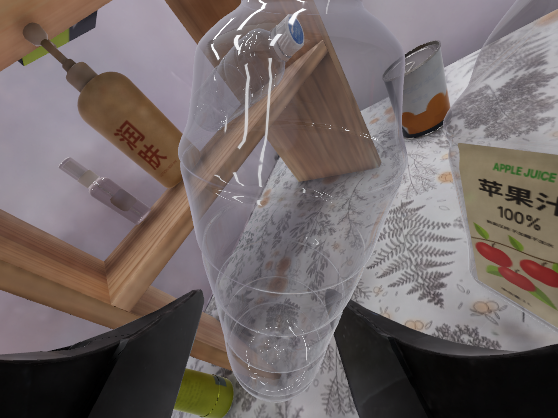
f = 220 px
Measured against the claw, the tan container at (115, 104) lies left.
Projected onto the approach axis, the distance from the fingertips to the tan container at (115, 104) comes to 20.1 cm.
